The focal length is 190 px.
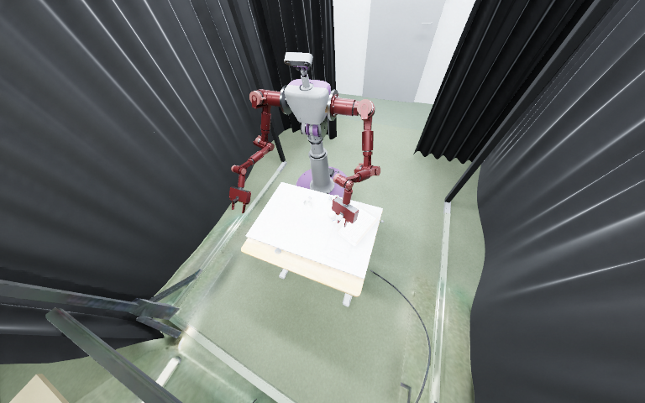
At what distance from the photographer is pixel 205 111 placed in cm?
171.0

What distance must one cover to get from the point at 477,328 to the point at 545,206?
3.130 feet

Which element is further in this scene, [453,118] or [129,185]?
[453,118]

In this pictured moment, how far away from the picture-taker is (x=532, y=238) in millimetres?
1265

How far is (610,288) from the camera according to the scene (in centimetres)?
73.2

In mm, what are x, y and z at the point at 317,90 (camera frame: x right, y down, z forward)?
(-32, -658, 1131)

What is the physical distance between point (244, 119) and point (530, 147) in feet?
9.053

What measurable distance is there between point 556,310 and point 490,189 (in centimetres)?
128.8

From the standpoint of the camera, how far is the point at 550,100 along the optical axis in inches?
57.10

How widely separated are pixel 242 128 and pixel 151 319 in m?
1.992

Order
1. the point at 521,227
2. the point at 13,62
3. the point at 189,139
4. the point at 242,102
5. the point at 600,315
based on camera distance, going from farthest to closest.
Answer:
the point at 242,102
the point at 189,139
the point at 521,227
the point at 13,62
the point at 600,315

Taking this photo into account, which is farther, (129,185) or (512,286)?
(129,185)

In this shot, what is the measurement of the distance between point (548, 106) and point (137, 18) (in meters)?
2.842

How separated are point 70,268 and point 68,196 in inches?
18.29

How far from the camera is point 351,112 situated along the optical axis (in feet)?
3.766

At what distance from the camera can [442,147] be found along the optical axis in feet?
7.609

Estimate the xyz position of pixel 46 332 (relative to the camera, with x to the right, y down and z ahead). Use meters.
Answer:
(-1.340, 0.634, 0.930)

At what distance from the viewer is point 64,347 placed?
108.0 cm

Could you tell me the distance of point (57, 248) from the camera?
109.7 centimetres

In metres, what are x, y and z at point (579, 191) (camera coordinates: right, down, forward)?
(1.423, -0.058, 1.059)

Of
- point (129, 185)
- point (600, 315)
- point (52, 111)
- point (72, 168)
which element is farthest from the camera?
point (129, 185)

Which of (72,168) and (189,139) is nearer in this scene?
(72,168)

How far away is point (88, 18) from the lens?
0.964 m
